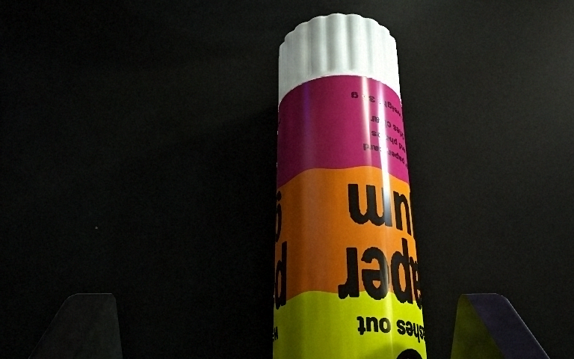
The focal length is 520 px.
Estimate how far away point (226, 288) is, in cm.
12.6
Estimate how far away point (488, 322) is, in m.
0.079
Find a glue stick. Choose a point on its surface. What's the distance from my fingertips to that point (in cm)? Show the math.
Where the fingertips would meet: at (290, 325), depth ≈ 9.6 cm
Glue stick: at (348, 221), depth ≈ 10.0 cm
Ahead = object depth - fingertip depth = 10.0 - 9.6 = 0.4 cm
Right of the fingertips ≈ 1.1 cm
Down from the fingertips ≈ -1.9 cm
Total distance = √(ahead² + right² + down²) = √(0.4² + 1.1² + (-1.9)²) = 2.2 cm
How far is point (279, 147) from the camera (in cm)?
11.9
